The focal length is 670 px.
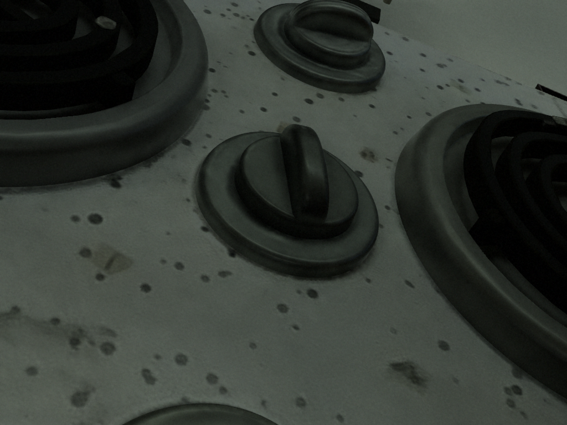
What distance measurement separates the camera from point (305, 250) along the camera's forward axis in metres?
0.17

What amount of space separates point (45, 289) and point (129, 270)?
0.02 meters

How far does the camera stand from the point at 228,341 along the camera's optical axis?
0.15m

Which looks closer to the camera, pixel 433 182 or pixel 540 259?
pixel 540 259

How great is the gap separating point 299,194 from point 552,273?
72mm

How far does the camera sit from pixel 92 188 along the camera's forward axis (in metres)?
0.17

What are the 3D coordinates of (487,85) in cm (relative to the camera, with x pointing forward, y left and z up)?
(29.3, -9.0, 5.6)

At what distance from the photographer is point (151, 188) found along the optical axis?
0.18 meters

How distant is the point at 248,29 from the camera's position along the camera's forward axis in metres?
0.26

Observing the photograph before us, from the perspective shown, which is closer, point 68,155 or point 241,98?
point 68,155

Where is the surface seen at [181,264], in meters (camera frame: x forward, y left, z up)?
(0.161, 0.025, -0.013)

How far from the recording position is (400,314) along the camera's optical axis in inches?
6.86

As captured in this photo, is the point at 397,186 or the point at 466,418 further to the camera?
the point at 397,186

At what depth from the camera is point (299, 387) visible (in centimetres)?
14.7

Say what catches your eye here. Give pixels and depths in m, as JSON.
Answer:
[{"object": "hob knob", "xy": [326, 33], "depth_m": 0.250}]

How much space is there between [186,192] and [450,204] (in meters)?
0.08

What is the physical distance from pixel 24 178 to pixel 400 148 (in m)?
0.13

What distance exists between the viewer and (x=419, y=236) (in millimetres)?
194
